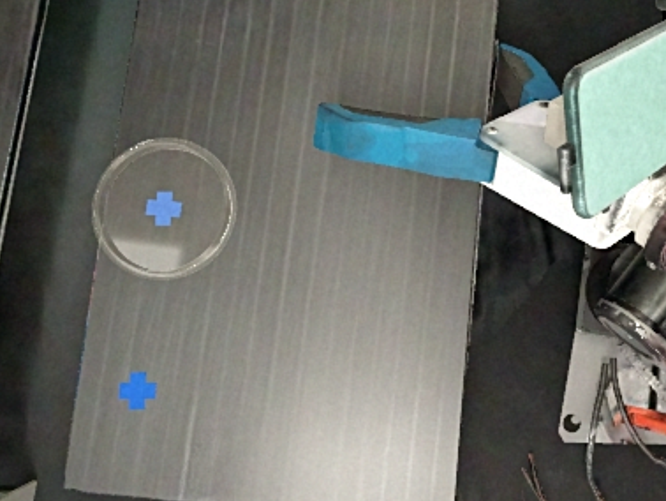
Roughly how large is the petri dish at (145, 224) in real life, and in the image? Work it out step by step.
Real span ~ 9.1 cm
Edge pixels: (91, 209), (235, 209)
Span in pixels = 235 - 91 = 144 px
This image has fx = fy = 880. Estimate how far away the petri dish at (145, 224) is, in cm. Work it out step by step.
Distance from the camera = focal length * real span / span in pixels = 880 * 9.1 / 144 = 55.6 cm
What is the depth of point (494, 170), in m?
0.52
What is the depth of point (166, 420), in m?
0.57
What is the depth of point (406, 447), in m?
0.57
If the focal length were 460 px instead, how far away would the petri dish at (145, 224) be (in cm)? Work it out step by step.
Distance from the camera = focal length * real span / span in pixels = 460 * 9.1 / 144 = 29.1 cm
